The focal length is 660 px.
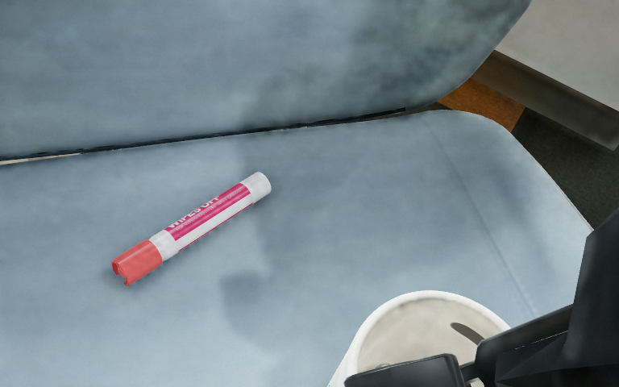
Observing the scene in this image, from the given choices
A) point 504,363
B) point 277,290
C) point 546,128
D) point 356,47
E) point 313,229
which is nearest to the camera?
point 504,363

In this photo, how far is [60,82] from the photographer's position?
41.8 centimetres

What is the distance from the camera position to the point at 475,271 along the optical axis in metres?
0.432

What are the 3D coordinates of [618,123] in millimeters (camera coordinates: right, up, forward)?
(644, 145, 1369)

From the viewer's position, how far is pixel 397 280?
16.77 inches

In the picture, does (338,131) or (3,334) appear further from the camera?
(338,131)

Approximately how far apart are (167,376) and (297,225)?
0.425ft

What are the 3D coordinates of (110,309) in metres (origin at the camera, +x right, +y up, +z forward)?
(-0.117, -0.068, 0.386)

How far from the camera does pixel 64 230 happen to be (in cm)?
41.2

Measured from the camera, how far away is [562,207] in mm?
443

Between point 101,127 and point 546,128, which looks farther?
point 546,128

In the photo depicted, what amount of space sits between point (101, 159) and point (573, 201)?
1.089 m

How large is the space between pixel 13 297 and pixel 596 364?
0.352m

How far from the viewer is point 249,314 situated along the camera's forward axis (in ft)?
1.304

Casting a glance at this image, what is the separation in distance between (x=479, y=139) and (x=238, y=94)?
0.183 metres

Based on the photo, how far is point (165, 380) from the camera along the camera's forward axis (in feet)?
1.203

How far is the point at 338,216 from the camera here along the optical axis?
44.9 cm

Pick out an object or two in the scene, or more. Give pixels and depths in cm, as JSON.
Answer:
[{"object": "marker", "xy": [193, 230], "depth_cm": 41.2}]
